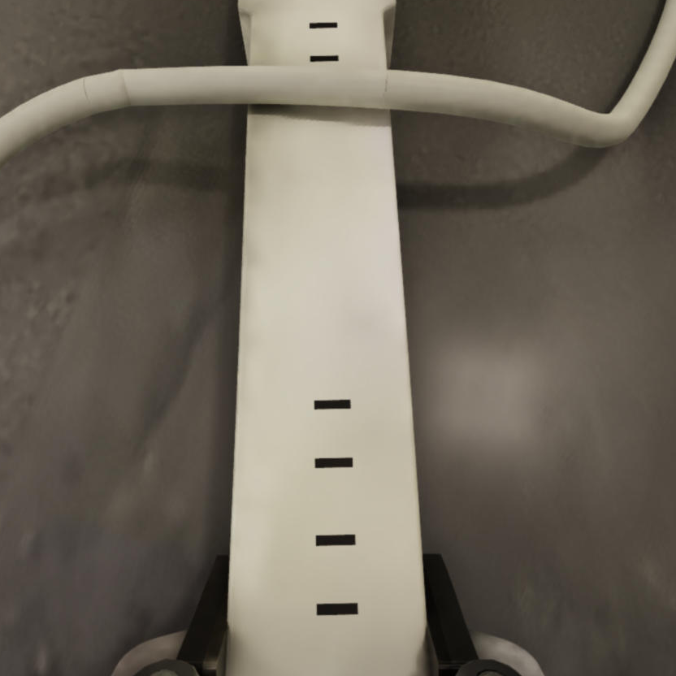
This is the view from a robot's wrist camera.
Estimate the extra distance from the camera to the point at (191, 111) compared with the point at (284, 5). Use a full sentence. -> Relative to the point at (284, 5), the point at (191, 111) is further back by 2.6 cm.
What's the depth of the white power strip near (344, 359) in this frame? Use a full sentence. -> The picture puts the white power strip near (344, 359) at a depth of 12.3 cm.
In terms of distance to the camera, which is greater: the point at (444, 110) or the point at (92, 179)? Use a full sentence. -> Of the two, the point at (444, 110) and the point at (92, 179), the farther is the point at (92, 179).
